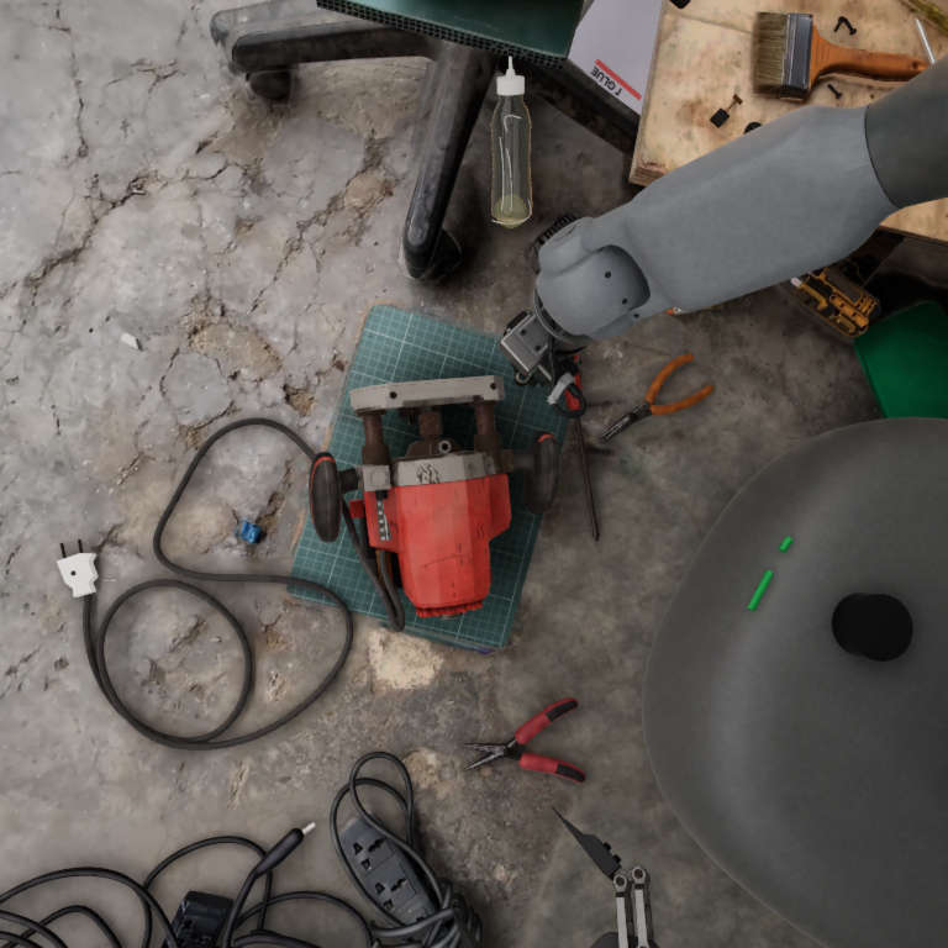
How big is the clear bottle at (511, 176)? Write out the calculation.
True span: about 15.3 cm
Endpoints: (511, 95), (511, 228)
Apparent span = 228 - 95 = 133 px
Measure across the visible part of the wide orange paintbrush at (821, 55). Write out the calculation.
True span: about 18.8 cm
Endpoints: (753, 54), (920, 58)
Apparent span = sqrt((920 - 753)^2 + (58 - 54)^2) = 167 px
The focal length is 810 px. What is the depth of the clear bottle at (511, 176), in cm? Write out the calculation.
Distance from the camera = focal length * true span / apparent span = 810 * 15.3 / 133 = 93.2 cm
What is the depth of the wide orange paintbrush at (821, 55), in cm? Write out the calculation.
Distance from the camera = focal length * true span / apparent span = 810 * 18.8 / 167 = 91.2 cm
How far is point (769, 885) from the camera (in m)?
0.75
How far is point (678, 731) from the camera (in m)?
0.80
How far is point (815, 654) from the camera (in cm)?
75.0
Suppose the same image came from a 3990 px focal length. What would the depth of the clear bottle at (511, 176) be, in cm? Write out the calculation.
Distance from the camera = focal length * true span / apparent span = 3990 * 15.3 / 133 = 459.0 cm
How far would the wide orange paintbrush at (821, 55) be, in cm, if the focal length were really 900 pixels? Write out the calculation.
Distance from the camera = focal length * true span / apparent span = 900 * 18.8 / 167 = 101.3 cm
